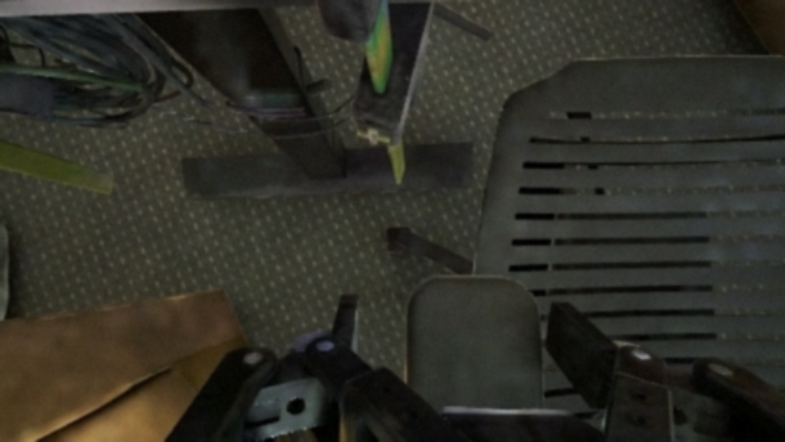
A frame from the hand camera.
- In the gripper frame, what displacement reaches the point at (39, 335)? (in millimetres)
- left 337 millimetres, then down 103 millimetres, then forward 171 millimetres
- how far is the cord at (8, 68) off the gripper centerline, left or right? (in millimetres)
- left 210 millimetres
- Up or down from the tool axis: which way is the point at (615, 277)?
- down
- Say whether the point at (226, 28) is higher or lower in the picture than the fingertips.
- higher
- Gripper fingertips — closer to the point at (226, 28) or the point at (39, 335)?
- the point at (226, 28)
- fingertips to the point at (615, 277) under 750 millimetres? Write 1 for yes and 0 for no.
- 1
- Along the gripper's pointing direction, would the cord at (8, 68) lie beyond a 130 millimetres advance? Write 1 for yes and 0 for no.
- 0
